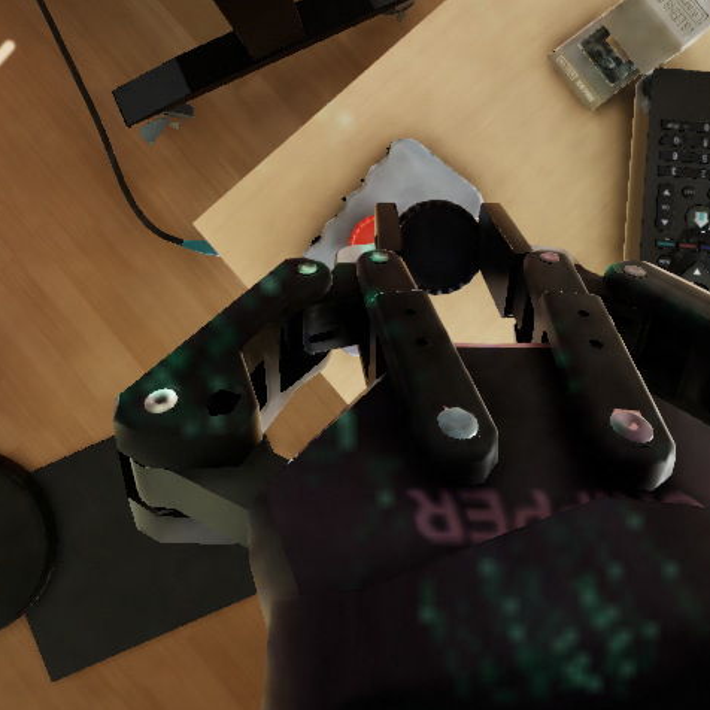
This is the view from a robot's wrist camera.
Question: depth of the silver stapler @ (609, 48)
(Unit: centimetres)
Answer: 22.1 centimeters.

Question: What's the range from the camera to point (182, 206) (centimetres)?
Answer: 96.6 centimeters.

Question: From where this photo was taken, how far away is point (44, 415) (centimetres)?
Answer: 109.5 centimeters.

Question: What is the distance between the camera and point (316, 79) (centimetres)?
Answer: 88.7 centimeters.

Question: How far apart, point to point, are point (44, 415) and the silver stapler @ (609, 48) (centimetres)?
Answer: 118.2 centimeters.

